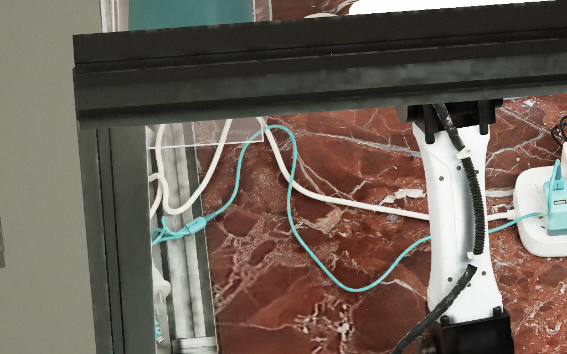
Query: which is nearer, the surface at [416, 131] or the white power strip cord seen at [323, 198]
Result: The surface at [416, 131].
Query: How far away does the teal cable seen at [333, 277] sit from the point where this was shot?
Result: 236 cm.
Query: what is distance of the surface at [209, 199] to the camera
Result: 242 cm.
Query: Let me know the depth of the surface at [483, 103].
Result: 207 cm.
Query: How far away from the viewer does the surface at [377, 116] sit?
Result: 249 cm.
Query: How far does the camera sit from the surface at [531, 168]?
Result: 242 cm.
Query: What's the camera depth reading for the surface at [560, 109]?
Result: 250 cm.
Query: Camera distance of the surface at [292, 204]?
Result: 242 cm.
